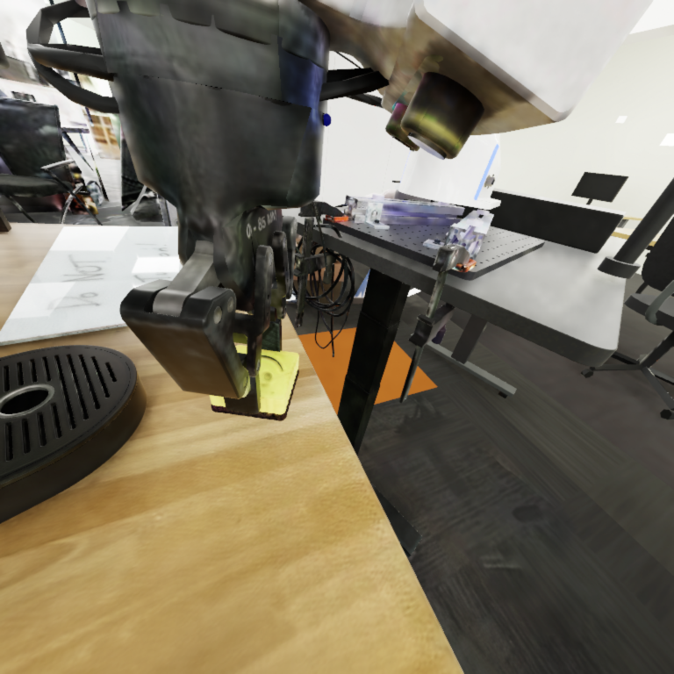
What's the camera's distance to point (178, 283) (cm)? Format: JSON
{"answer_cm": 8.8}
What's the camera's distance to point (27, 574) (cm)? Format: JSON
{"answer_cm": 12.7}
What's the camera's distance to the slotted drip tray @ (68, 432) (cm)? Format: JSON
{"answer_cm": 15.5}
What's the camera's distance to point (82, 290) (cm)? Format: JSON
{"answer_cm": 32.6}
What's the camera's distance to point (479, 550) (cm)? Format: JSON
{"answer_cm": 79.1}
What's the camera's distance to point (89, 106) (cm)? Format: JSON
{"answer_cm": 8.9}
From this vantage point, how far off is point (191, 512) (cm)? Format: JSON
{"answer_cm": 15.6}
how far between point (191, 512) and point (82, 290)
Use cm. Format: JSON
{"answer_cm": 33.3}
